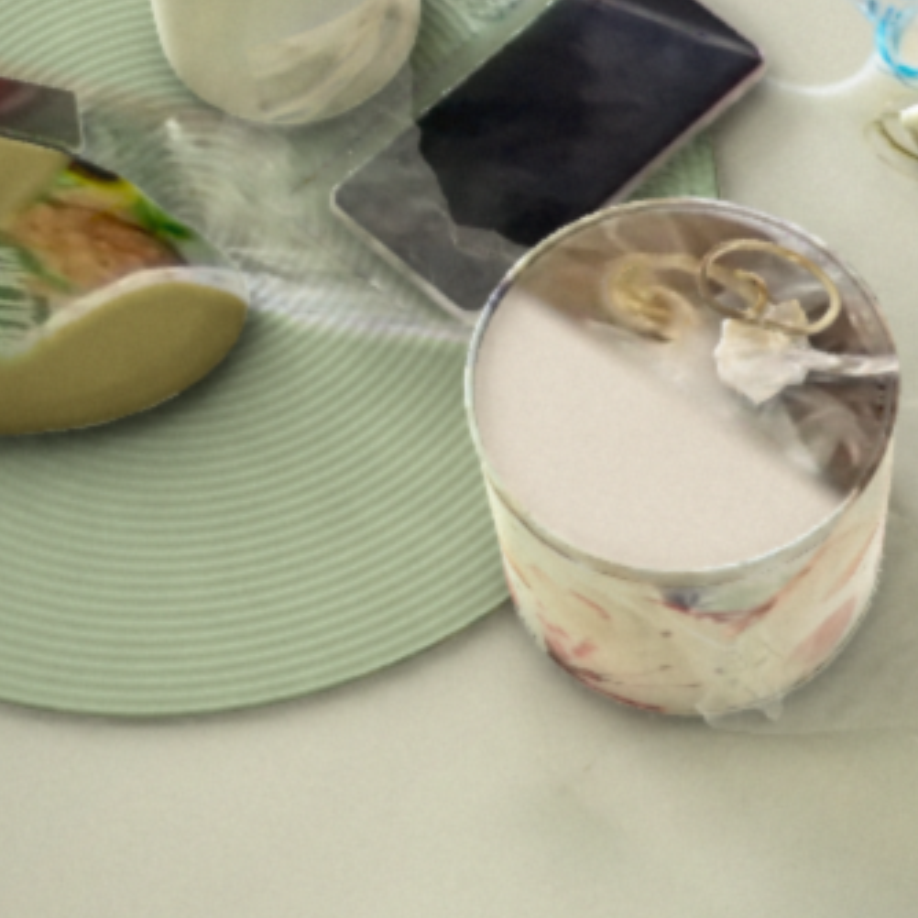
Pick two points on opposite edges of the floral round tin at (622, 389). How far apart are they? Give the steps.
True size ≈ 13.5 cm
Edge pixels: (484, 476), (838, 254)
Size in the image = √((838 - 484)² + (476 - 254)²) = 418 px
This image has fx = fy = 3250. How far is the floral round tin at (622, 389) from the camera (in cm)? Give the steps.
Depth = focal length · true size / size in the image = 3250 · 13.5 / 418 = 105.0 cm
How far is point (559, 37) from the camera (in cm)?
118.2
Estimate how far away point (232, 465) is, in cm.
111.0
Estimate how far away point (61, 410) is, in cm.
110.2
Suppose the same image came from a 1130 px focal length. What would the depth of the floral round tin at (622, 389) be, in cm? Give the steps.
Depth = focal length · true size / size in the image = 1130 · 13.5 / 418 = 36.5 cm
